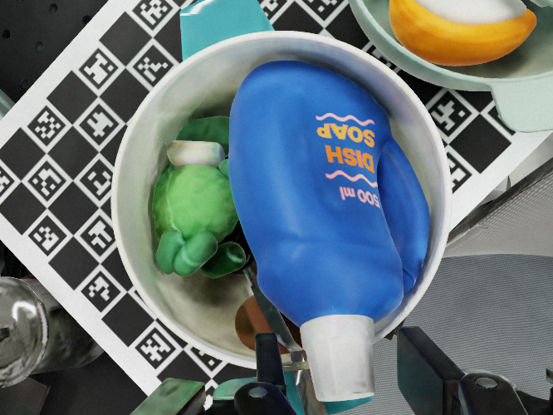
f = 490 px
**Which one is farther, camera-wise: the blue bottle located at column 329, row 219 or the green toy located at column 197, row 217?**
the green toy

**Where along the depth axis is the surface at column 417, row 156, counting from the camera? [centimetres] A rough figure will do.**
21 cm

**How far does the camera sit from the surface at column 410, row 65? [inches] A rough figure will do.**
8 in

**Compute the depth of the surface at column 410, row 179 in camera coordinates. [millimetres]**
198 mm

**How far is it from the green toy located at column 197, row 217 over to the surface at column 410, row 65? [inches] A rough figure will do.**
4 in

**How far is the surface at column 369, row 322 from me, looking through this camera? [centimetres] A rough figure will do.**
16 cm

